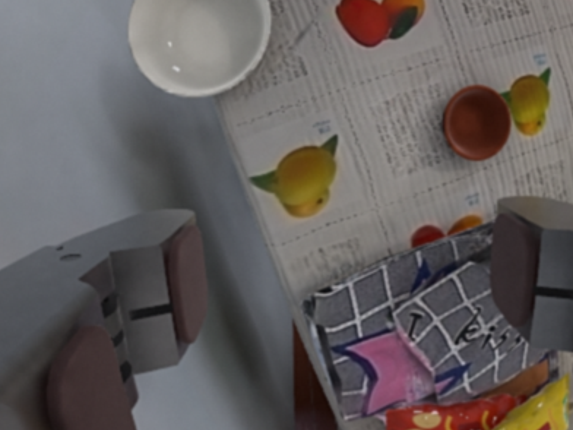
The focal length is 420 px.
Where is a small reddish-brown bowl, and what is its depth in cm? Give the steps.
Pixel: (486, 116)
Edge pixels: (477, 84), (477, 160)
Size in pixels = 160 - 84 = 76 px
Real size ≈ 7.4 cm
Distance = focal length · real size / size in pixels = 420 · 7.4 / 76 = 40.9 cm
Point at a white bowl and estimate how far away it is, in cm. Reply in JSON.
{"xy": [198, 41], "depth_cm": 38.4}
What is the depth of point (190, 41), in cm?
38.3
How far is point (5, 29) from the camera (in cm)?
25.6
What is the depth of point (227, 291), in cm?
66.2
